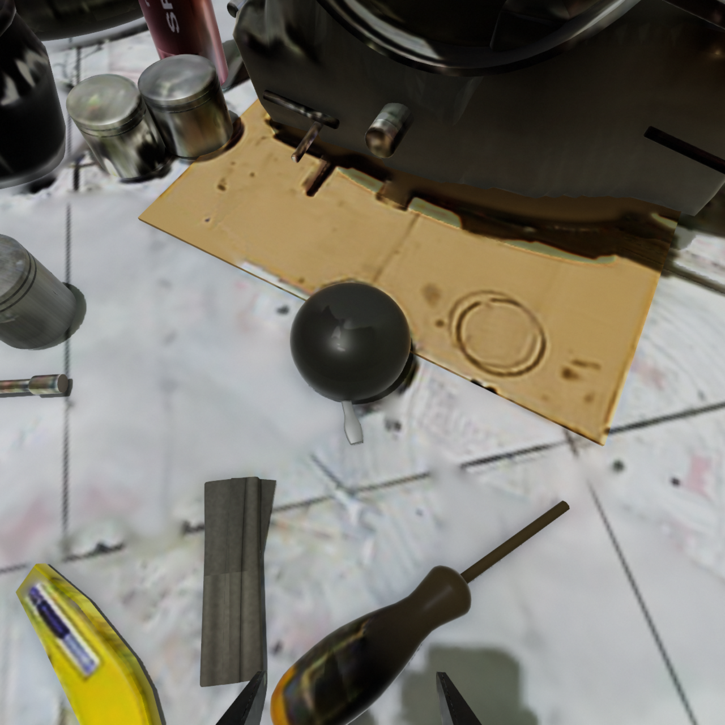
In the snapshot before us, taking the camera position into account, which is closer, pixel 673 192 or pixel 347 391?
pixel 347 391

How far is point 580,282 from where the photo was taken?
0.33 metres

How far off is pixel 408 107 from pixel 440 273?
11.0 cm

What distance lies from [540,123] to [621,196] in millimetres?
135

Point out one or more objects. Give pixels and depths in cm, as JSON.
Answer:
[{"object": "dark grey dome", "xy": [360, 338], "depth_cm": 26.9}, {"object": "dark grey block", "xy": [239, 504], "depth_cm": 25.7}, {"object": "yellow utility knife", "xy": [97, 692], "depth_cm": 22.0}, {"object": "small piston", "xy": [118, 145], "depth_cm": 34.3}, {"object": "brown cardboard sheet", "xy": [566, 306], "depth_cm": 32.1}]

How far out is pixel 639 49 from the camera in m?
0.22

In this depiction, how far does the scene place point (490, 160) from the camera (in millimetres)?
318

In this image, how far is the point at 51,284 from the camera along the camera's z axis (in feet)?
0.96

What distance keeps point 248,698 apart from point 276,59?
34.8 centimetres

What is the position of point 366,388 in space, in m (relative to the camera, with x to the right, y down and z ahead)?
(0.002, 0.016, 0.275)

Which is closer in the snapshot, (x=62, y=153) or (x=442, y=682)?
(x=442, y=682)

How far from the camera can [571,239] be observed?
13.56 inches

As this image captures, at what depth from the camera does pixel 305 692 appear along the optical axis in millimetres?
205

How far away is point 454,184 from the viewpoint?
36.6cm

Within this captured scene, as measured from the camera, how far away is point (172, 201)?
356 mm

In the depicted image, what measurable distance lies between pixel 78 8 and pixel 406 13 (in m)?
0.33

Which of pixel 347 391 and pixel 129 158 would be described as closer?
pixel 347 391

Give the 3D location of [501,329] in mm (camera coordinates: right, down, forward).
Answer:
(96, -23, 313)
